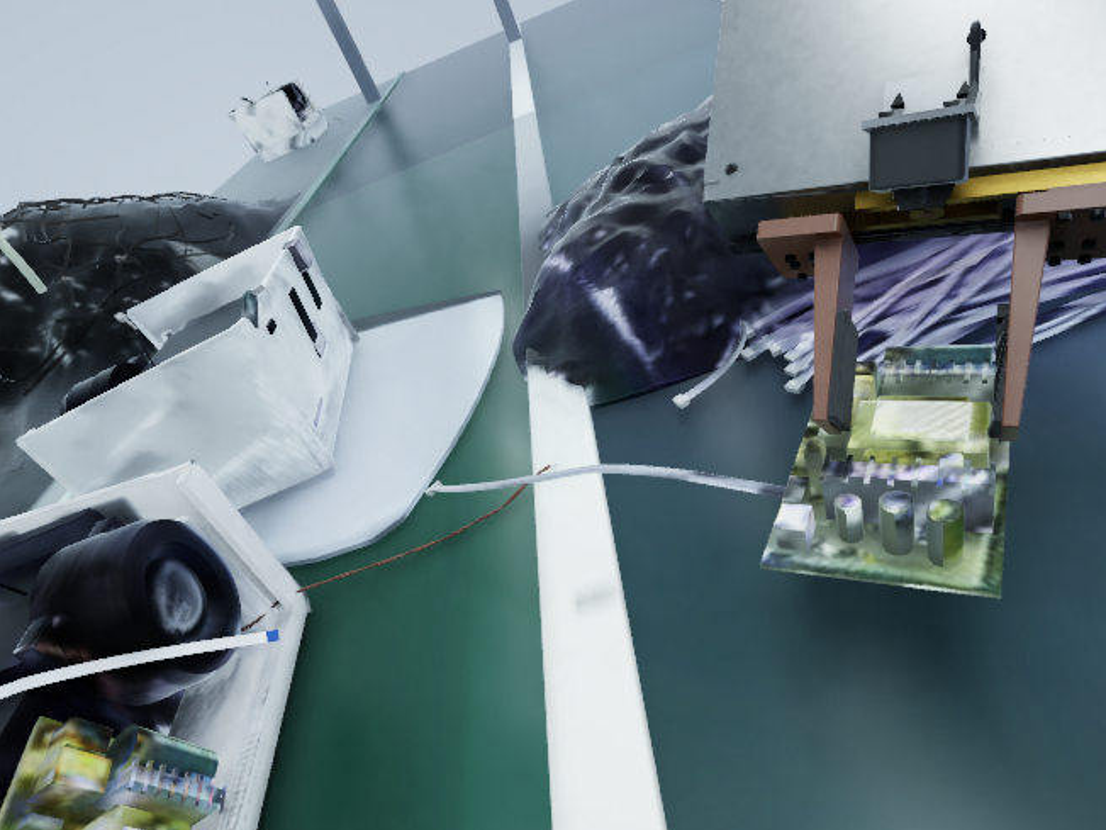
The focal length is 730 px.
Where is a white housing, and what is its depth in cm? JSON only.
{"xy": [279, 413], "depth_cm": 48.9}
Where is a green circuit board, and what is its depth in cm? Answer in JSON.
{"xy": [884, 515], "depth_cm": 22.0}
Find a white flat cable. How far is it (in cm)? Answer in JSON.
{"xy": [151, 654], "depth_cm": 29.7}
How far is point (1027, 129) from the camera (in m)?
0.21
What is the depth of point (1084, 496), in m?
0.30
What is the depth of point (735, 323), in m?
0.47
